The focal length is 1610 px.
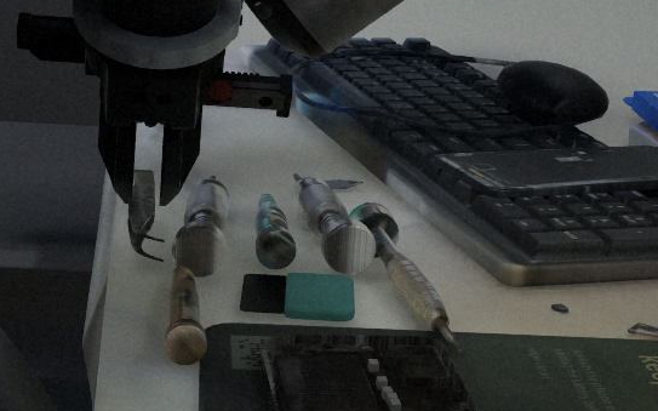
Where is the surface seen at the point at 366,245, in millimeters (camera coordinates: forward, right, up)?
(709, 17, -18)

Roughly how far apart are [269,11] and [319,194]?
13.24 inches

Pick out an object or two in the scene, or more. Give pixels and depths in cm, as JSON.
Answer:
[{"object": "grey tweezers", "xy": [143, 206], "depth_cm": 70.2}, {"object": "black computer mouse", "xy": [544, 80], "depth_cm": 91.2}, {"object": "brown screwdriver", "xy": [184, 307], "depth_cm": 62.8}, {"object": "long silver screwdriver", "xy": [432, 310], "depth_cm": 65.0}, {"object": "phone screen assembly", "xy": [584, 167], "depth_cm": 82.0}]

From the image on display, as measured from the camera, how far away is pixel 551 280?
0.71m

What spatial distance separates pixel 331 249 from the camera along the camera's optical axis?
27.80 inches

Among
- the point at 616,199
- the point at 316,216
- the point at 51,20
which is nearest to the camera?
the point at 51,20

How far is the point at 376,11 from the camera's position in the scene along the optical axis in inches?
17.18

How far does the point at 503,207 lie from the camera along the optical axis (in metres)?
0.76

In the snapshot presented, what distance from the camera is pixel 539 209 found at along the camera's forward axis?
764 millimetres

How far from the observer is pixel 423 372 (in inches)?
23.91

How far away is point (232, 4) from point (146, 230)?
0.11 m

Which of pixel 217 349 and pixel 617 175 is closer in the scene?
pixel 217 349

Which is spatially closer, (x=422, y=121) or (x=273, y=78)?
(x=273, y=78)

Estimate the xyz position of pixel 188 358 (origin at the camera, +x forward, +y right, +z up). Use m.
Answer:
(0.606, -0.053, -0.058)

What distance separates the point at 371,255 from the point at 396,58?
0.38 meters

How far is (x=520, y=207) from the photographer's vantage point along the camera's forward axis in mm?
764

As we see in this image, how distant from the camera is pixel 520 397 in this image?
59.7cm

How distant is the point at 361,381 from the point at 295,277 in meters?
0.12
